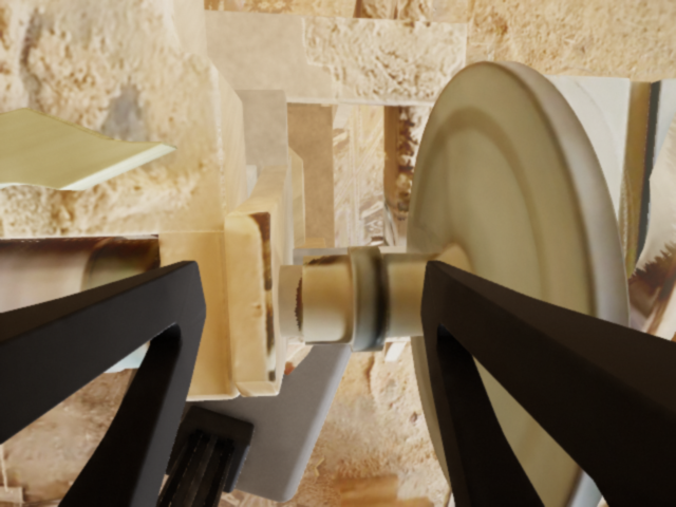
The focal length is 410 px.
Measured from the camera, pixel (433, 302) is 8.2 cm away.
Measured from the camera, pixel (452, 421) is 7.1 cm away.
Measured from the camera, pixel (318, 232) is 57.5 cm away.
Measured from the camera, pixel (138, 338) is 6.4 cm away.
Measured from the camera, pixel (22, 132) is 17.4 cm away.
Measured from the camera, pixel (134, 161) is 18.5 cm away.
